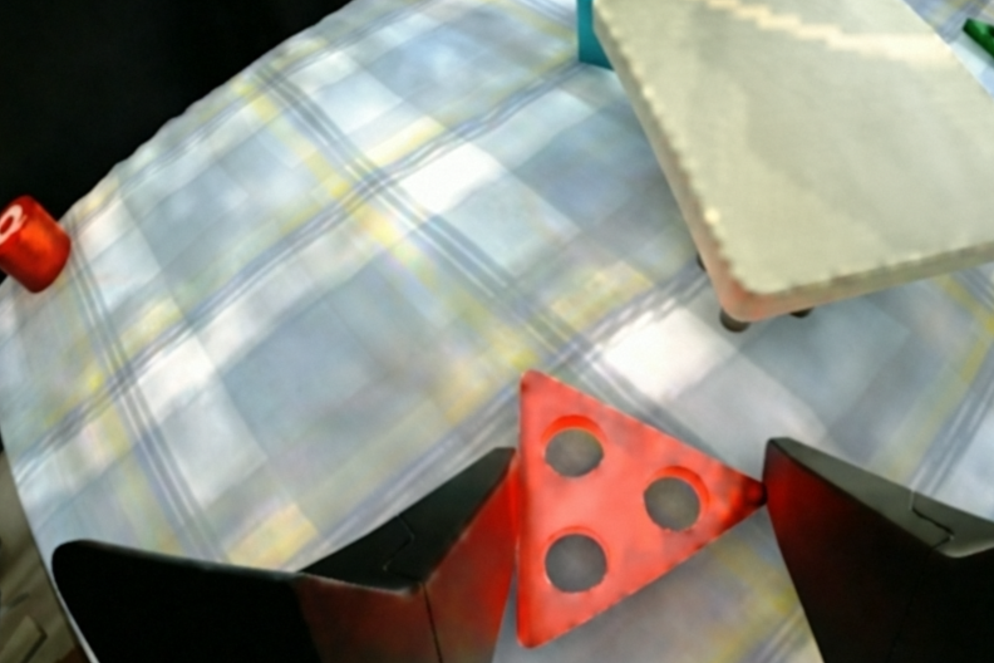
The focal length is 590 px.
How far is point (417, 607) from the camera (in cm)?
5.6
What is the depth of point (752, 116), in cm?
12.5
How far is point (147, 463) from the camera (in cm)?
14.5
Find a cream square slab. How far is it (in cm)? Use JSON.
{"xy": [861, 126], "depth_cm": 12.3}
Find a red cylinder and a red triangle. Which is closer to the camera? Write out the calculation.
Red cylinder: at (19, 226), depth ≈ 15.8 cm
Red triangle: at (628, 440), depth ≈ 11.0 cm
Comparison: 11.0 < 15.8
Answer: red triangle
